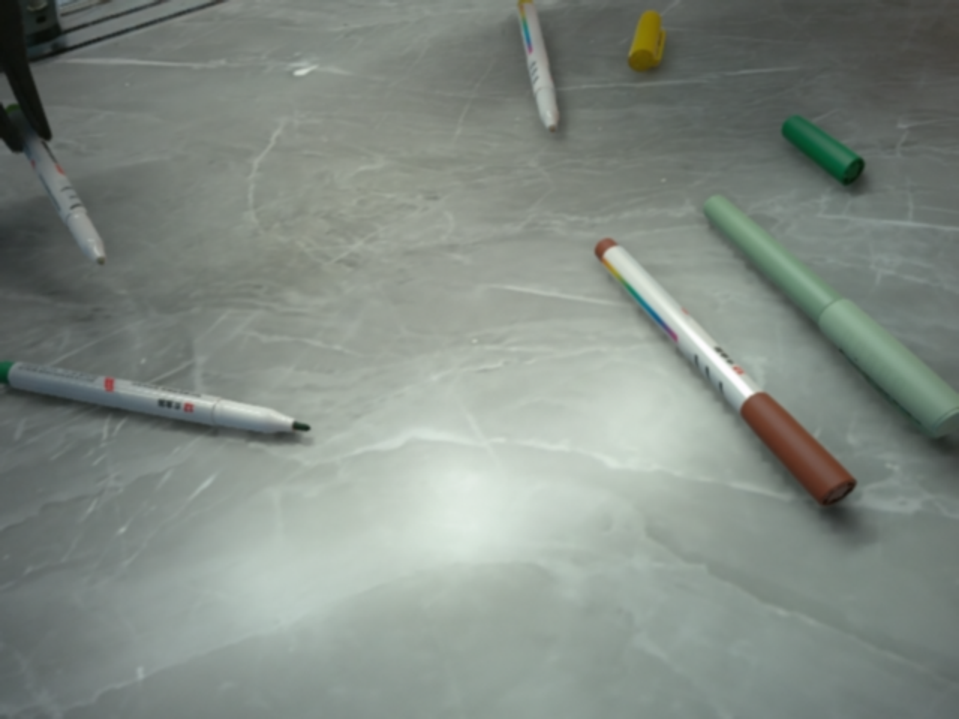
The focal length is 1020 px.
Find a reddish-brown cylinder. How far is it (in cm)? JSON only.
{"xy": [817, 483], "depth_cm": 28.0}
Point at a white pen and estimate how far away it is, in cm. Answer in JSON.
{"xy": [72, 222], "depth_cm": 40.1}
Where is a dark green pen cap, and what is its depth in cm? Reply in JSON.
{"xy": [815, 137], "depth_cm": 40.3}
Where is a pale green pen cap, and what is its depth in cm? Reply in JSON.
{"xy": [902, 372], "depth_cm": 29.7}
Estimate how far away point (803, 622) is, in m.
0.264
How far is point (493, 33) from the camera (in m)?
0.541
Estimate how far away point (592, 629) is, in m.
0.272
